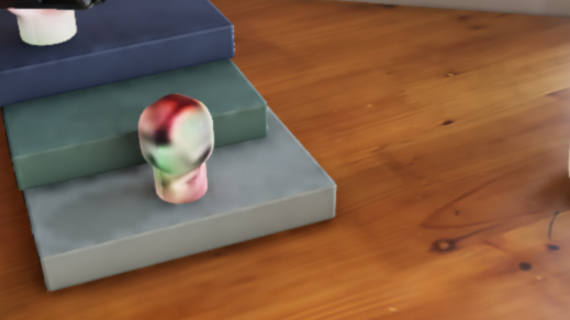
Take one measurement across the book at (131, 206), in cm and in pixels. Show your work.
Actual size ≈ 17.1 cm
Edges: (31, 232), (315, 159)
Size in the image = √((315 - 31)² + (232 - 159)²) = 293 px
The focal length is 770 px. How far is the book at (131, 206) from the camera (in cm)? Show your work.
Depth = focal length × actual size / size in the image = 770 × 17.1 / 293 = 44.9 cm
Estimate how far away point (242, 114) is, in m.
0.467
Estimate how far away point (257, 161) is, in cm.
46.1
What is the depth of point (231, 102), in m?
0.472
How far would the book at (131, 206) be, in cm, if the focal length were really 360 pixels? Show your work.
Depth = focal length × actual size / size in the image = 360 × 17.1 / 293 = 21.0 cm
